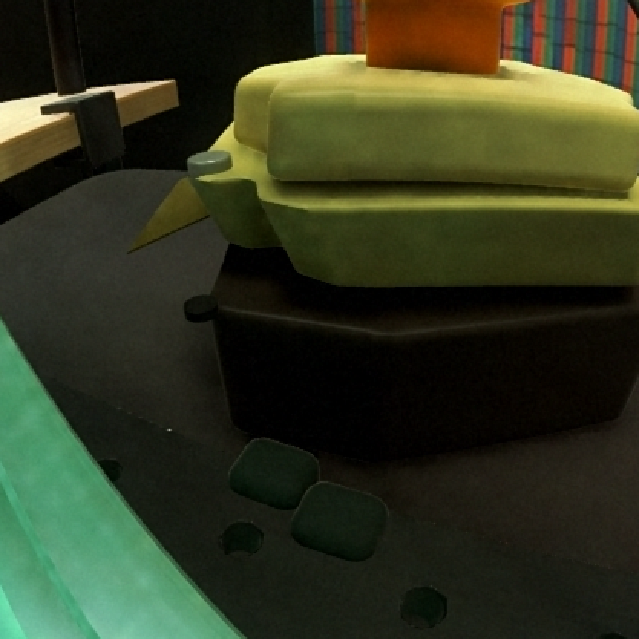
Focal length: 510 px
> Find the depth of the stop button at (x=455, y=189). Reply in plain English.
Roughly 67 millimeters from the viewpoint.
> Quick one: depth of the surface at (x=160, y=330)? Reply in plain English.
The depth is 124 millimeters.
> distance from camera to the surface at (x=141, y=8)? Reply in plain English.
552 millimeters or so.
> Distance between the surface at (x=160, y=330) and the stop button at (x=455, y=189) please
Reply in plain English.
Somewhere around 85 millimeters.
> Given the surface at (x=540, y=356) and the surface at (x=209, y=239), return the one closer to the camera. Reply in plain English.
the surface at (x=540, y=356)
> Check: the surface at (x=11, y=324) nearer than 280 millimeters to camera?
Yep.
